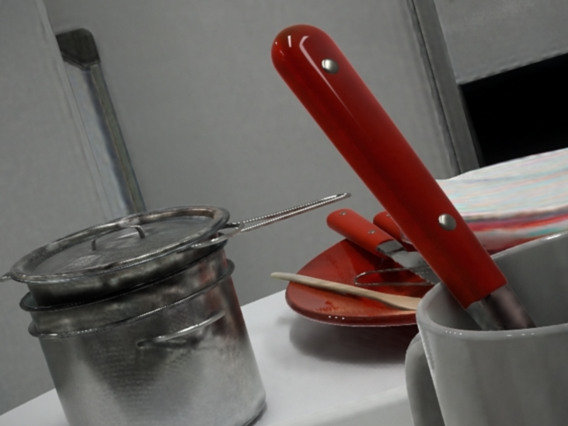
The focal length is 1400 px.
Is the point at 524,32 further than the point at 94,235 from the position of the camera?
Yes

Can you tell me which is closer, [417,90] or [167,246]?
[167,246]

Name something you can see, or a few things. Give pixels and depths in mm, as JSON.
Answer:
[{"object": "metal container", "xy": [200, 363], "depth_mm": 589}, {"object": "red handled utensil", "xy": [399, 168], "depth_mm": 348}, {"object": "wooden spoon", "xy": [412, 305], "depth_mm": 690}]

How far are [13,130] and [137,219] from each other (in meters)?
0.742

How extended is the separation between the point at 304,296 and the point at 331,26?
82.0cm

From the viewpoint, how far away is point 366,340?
2.250 ft

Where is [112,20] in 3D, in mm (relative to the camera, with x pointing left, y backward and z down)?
(183, -1490, -205)

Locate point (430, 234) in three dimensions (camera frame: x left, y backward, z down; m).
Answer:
(-0.036, -0.343, 0.005)

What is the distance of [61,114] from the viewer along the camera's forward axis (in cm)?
136.7

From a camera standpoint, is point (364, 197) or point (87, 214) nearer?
point (87, 214)

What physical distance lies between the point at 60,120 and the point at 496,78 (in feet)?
1.520

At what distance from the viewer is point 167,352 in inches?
22.93

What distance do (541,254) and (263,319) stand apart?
43.5 centimetres

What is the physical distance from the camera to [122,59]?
4.915 ft

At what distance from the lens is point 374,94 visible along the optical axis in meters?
1.511

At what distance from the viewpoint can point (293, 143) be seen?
1.519m

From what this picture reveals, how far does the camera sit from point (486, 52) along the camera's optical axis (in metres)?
1.494

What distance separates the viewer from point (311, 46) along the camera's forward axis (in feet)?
1.173
